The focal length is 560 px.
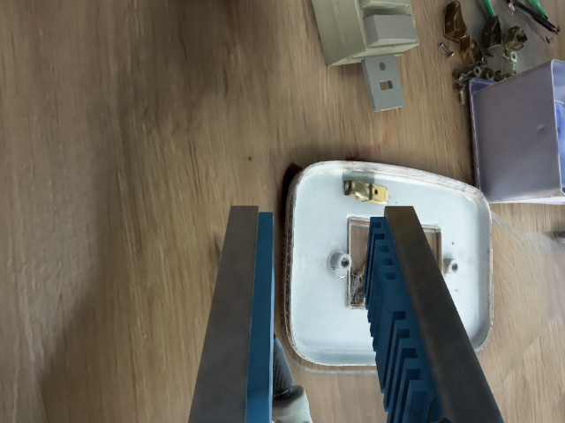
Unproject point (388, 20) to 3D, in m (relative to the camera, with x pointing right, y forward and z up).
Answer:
(0.044, 0.231, 0.080)

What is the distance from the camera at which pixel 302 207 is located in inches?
9.45

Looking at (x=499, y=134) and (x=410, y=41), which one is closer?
(x=410, y=41)

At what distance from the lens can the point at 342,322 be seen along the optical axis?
24.7 centimetres

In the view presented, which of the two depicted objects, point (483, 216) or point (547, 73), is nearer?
point (547, 73)

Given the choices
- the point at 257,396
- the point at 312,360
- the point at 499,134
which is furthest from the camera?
the point at 499,134

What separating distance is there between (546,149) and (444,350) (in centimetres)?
21.7

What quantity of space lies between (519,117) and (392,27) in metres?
0.091

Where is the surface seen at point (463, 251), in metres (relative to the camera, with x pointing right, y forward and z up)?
(0.096, 0.294, -0.021)

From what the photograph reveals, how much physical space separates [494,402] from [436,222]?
218 millimetres

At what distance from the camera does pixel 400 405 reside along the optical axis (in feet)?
0.278

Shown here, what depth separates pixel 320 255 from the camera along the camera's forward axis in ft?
0.798

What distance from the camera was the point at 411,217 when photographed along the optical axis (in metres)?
0.111

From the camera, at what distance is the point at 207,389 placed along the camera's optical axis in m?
0.075

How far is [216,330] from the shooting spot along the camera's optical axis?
0.085 m

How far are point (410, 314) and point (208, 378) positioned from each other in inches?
1.33

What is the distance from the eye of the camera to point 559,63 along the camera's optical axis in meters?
0.270
